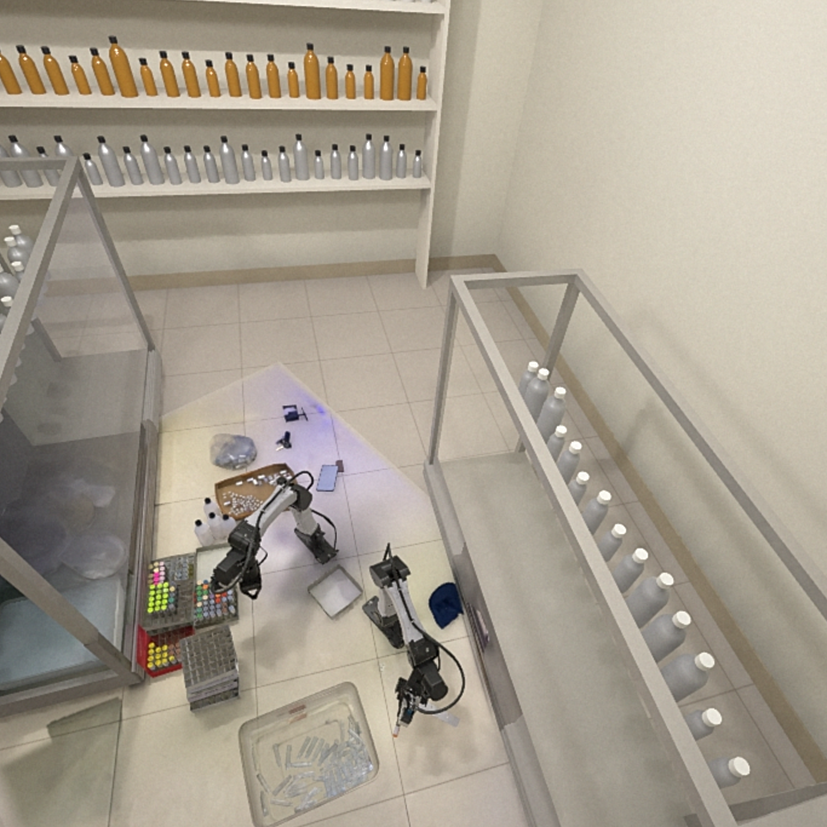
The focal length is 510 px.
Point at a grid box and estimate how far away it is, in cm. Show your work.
Position in the image: (199, 649)
Opposite edges: (199, 633), (215, 680)
Apparent span = sqrt((215 - 199)**2 + (680 - 633)**2) = 50 px
Actual span ~ 15.6 cm
Distance = focal length * actual span / apparent span = 510 * 15.6 / 50 = 159.1 cm
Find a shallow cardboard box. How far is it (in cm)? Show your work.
Position in the image: (344, 596)
Opposite edges: (318, 604), (352, 576)
Apparent span = sqrt((352 - 318)**2 + (604 - 576)**2) = 44 px
Actual span ~ 15.6 cm
Distance = focal length * actual span / apparent span = 510 * 15.6 / 44 = 180.8 cm
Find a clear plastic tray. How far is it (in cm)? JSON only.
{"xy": [275, 725], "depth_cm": 161.0}
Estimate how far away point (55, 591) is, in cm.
118.9
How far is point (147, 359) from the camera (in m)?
2.46
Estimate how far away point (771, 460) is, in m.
1.63
